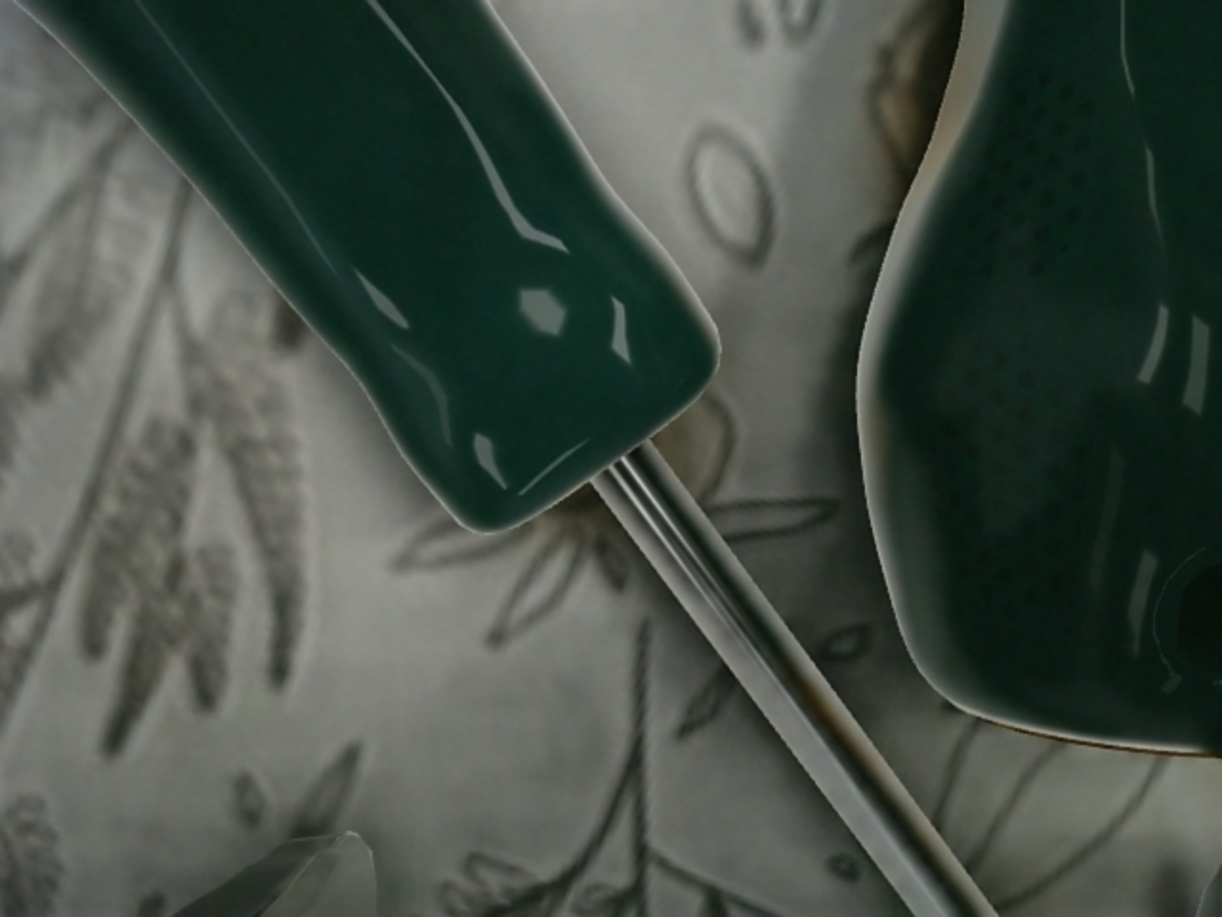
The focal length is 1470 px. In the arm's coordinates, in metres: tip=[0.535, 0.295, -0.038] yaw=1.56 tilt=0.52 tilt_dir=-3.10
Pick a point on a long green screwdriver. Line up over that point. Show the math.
Long green screwdriver: at (361, 123)
Spot straight below the gripper: (779, 759)
Gap right in the picture ≈ -0.026 m
Gap up in the picture ≈ 0.047 m
Picture right, in the arm's axes = (cos(yaw), sin(yaw)) = (cos(1.56), sin(1.56)) = (0.011, 1.000)
Picture up, in the arm's axes = (-sin(yaw), cos(yaw)) = (-1.000, 0.011)
Move = gap right · picture right + gap up · picture up = -0.026 · (0.011, 1.000) + 0.047 · (-1.000, 0.011) = (-0.047, -0.025) m
Goal = tip + move = (0.535, 0.295) + (-0.047, -0.025) = (0.488, 0.270) m
Distance to move = √((-0.047)² + (-0.025)²) = 0.053 m
Already lined up (within 0.02 m)? 0.053 ≥ 0.02, so no
